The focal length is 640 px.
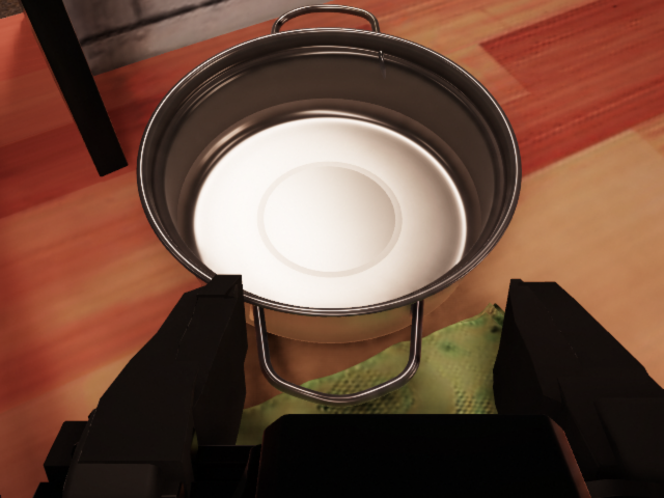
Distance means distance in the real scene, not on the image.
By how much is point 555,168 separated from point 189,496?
160 mm

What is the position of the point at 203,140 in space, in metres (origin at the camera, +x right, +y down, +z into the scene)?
(-0.039, -0.033, 0.195)

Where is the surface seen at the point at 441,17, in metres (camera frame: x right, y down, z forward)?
(0.042, -0.089, 0.247)

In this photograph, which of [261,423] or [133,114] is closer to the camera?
[261,423]

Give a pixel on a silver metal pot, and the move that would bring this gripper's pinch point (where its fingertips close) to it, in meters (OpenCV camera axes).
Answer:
[351, 251], offset (-0.002, -0.015, 0.054)

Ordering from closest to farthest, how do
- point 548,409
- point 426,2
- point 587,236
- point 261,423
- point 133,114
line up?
1. point 548,409
2. point 261,423
3. point 587,236
4. point 133,114
5. point 426,2

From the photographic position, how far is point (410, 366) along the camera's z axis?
0.137 m

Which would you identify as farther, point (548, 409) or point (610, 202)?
point (610, 202)

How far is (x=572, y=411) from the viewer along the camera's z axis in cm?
9.0

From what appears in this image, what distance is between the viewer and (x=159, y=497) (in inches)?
3.26

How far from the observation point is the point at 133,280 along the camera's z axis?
0.178 meters

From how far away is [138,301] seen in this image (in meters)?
0.175

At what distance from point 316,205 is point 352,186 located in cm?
1.3

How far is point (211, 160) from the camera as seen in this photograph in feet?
0.656

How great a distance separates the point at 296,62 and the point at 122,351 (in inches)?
3.89

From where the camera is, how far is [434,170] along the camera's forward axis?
201mm

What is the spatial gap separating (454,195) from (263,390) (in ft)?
0.272

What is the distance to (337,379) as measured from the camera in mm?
152
